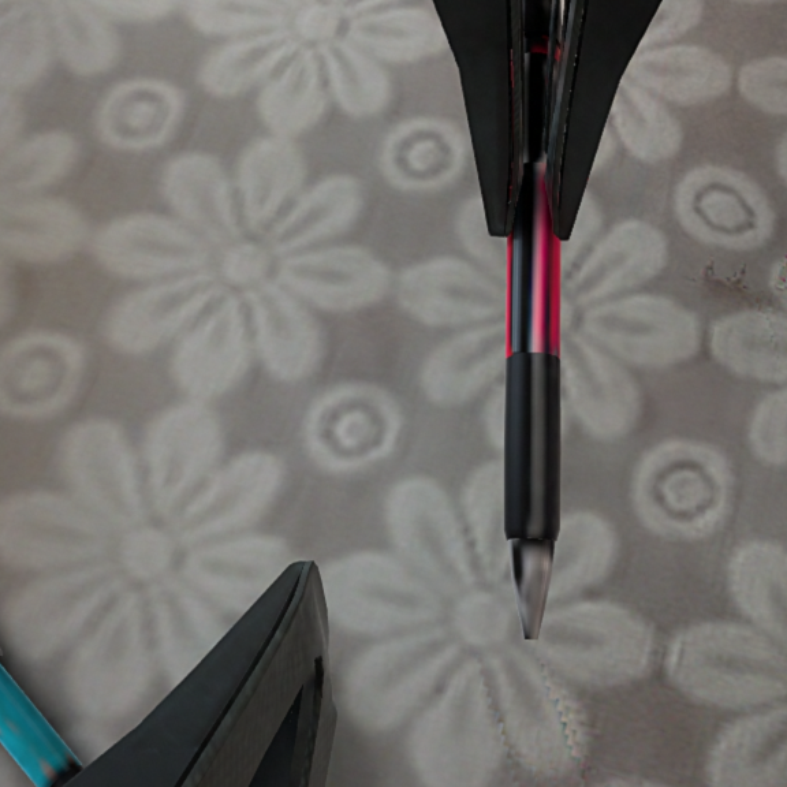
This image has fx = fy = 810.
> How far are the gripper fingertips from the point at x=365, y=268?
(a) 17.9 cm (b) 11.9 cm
a
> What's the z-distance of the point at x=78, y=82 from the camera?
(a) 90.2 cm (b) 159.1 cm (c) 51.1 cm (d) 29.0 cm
d
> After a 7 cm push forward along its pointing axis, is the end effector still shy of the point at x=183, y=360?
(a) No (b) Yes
b
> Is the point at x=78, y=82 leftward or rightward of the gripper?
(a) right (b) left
b
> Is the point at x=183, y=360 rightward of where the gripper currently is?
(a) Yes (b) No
b
